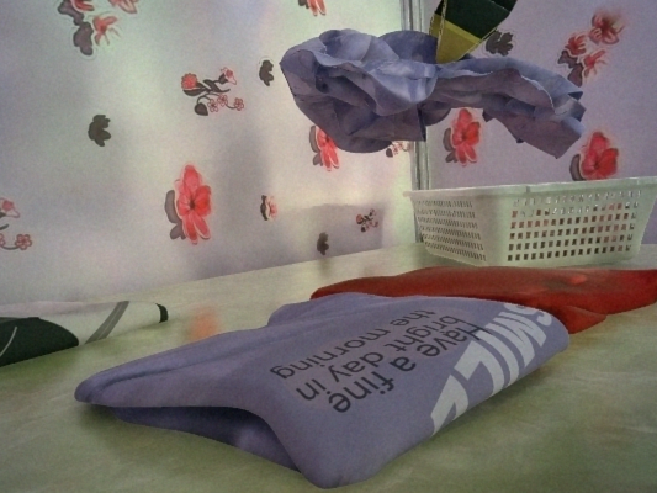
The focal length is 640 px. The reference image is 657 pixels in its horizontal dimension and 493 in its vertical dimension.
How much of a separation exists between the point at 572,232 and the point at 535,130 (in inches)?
8.23

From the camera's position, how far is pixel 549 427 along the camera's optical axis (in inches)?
11.62

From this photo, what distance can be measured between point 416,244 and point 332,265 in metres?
0.334

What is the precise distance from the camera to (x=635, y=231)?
0.798 metres

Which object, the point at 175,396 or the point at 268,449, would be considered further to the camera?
the point at 175,396

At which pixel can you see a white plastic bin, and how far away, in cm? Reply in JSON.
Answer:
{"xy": [544, 195], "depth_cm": 76.1}

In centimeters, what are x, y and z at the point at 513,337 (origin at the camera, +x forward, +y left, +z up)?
(34.4, -9.9, -4.8)

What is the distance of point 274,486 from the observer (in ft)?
0.820

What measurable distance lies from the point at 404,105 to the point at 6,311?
398mm

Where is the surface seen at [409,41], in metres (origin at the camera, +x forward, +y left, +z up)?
(0.607, -0.077, 0.194)

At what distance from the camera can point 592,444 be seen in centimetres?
27.4

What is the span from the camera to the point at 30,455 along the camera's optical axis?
0.968 ft

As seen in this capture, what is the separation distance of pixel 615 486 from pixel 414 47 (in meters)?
0.467

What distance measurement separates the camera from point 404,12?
135.6cm

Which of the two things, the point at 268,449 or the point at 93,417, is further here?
the point at 93,417

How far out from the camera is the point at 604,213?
2.567 ft

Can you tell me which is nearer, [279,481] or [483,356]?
[279,481]

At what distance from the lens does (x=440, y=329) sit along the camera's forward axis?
13.25 inches
